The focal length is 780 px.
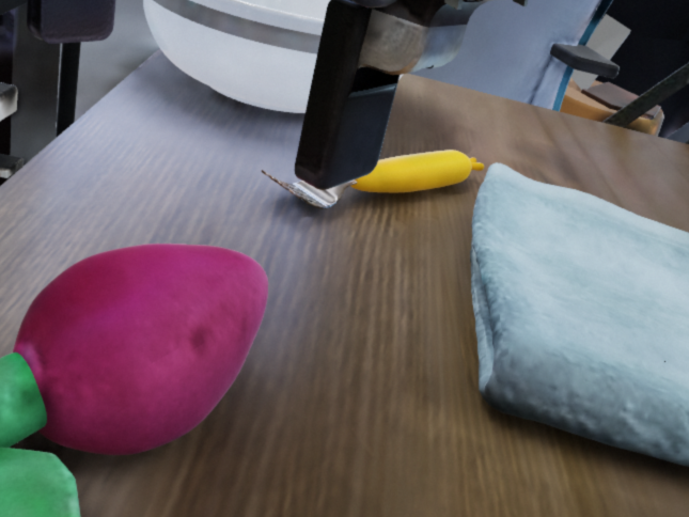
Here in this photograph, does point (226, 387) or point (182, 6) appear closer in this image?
point (226, 387)

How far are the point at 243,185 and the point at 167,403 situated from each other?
192 millimetres

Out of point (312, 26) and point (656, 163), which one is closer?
point (312, 26)

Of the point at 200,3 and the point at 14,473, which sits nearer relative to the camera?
the point at 14,473

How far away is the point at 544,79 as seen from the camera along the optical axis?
3.694ft

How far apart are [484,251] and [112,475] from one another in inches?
6.48

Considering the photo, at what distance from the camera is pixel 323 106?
0.15m

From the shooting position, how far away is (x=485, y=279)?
0.942 feet

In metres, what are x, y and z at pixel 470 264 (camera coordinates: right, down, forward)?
(0.057, 0.003, 0.351)

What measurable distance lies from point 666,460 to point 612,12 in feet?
5.58

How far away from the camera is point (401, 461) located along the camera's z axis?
8.99 inches

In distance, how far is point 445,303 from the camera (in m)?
0.31

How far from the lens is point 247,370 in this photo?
9.79 inches

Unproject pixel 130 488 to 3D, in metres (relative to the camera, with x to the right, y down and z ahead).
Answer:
(-0.053, 0.058, 0.198)

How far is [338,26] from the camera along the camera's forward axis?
0.458 ft

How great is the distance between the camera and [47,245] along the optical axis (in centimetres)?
28.4

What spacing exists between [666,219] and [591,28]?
2.489 feet
